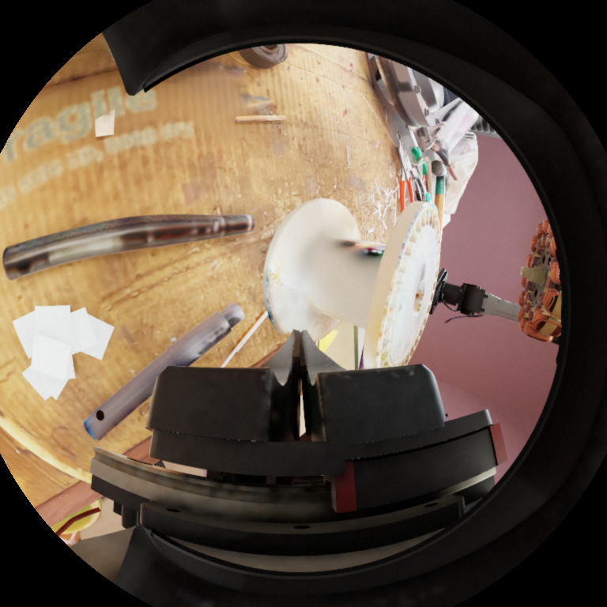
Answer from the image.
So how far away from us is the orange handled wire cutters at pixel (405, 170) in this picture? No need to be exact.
10in
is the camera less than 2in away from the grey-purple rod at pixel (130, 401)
Nope
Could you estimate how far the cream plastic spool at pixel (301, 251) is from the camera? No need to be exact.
6in
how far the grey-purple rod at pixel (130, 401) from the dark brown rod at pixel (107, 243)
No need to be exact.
3in
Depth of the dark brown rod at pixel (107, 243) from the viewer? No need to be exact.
3in
